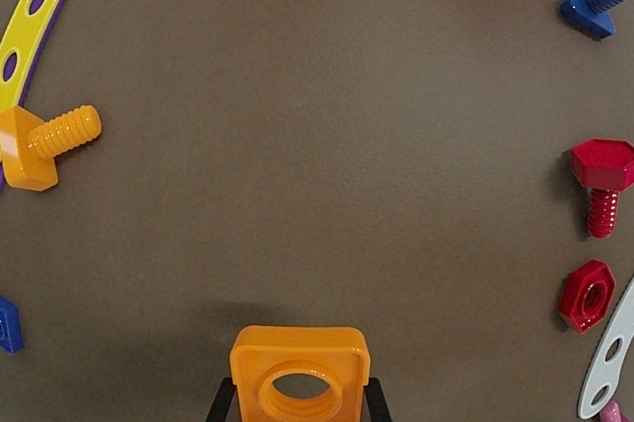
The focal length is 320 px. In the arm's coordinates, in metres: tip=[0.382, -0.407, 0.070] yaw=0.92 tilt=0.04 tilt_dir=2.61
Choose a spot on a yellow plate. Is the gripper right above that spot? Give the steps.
Yellow plate: pixel (7, 95)
Going straight down, the gripper lands at: (305, 323)
Offset right in the picture ≈ -0.212 m
Offset up in the picture ≈ 0.133 m
Picture right, in the arm's axes = (cos(yaw), sin(yaw)) = (cos(0.92), sin(0.92)) = (0.606, 0.796)
Picture up, in the arm's axes = (-sin(yaw), cos(yaw)) = (-0.796, 0.606)
Move = offset right × picture right + offset up × picture up = -0.212 × (0.606, 0.796) + 0.133 × (-0.796, 0.606) = (-0.234, -0.088) m
Goal = tip + move = (0.382, -0.407) + (-0.234, -0.088) = (0.148, -0.495) m
Distance to move = √((-0.234)² + (-0.088)²) = 0.250 m
Lined up (within 0.02 m)? 0.250 ≥ 0.02, so no
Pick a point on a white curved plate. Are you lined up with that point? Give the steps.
White curved plate: pixel (631, 316)
Going straight down, the gripper lands at: (305, 323)
Offset right in the picture ≈ 0.269 m
Offset up in the picture ≈ -0.039 m (as if seen from straight overhead; perspective puts the point's pixel above the landing spot)
Picture right, in the arm's axes = (cos(yaw), sin(yaw)) = (cos(0.92), sin(0.92)) = (0.606, 0.796)
Picture up, in the arm's axes = (-sin(yaw), cos(yaw)) = (-0.796, 0.606)
Move = offset right × picture right + offset up × picture up = 0.269 × (0.606, 0.796) + (-0.039) × (-0.796, 0.606) = (0.194, 0.190) m
Goal = tip + move = (0.382, -0.407) + (0.194, 0.190) = (0.576, -0.217) m
Distance to move = √(0.194² + 0.190²) = 0.272 m
Lined up (within 0.02 m)? 0.272 ≥ 0.02, so no
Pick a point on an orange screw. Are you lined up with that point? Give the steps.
Orange screw: pixel (18, 152)
Going straight down, the gripper lands at: (305, 323)
Offset right in the picture ≈ -0.147 m
Offset up in the picture ≈ 0.089 m
Picture right, in the arm's axes = (cos(yaw), sin(yaw)) = (cos(0.92), sin(0.92)) = (0.606, 0.796)
Picture up, in the arm's axes = (-sin(yaw), cos(yaw)) = (-0.796, 0.606)
Move = offset right × picture right + offset up × picture up = -0.147 × (0.606, 0.796) + 0.089 × (-0.796, 0.606) = (-0.160, -0.063) m
Goal = tip + move = (0.382, -0.407) + (-0.160, -0.063) = (0.222, -0.470) m
Distance to move = √((-0.160)² + (-0.063)²) = 0.172 m
Lined up (within 0.02 m)? 0.172 ≥ 0.02, so no
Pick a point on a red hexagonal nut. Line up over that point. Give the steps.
Red hexagonal nut: pixel (568, 308)
Going straight down, the gripper lands at: (305, 323)
Offset right in the picture ≈ 0.165 m
Offset up in the picture ≈ -0.006 m (as if seen from straight overhead; perspective puts the point's pixel above the landing spot)
Picture right, in the arm's axes = (cos(yaw), sin(yaw)) = (cos(0.92), sin(0.92)) = (0.606, 0.796)
Picture up, in the arm's axes = (-sin(yaw), cos(yaw)) = (-0.796, 0.606)
Move = offset right × picture right + offset up × picture up = 0.165 × (0.606, 0.796) + (-0.006) × (-0.796, 0.606) = (0.105, 0.128) m
Goal = tip + move = (0.382, -0.407) + (0.105, 0.128) = (0.487, -0.279) m
Distance to move = √(0.105² + 0.128²) = 0.166 m
Lined up already (within 0.02 m)? 0.166 ≥ 0.02, so no
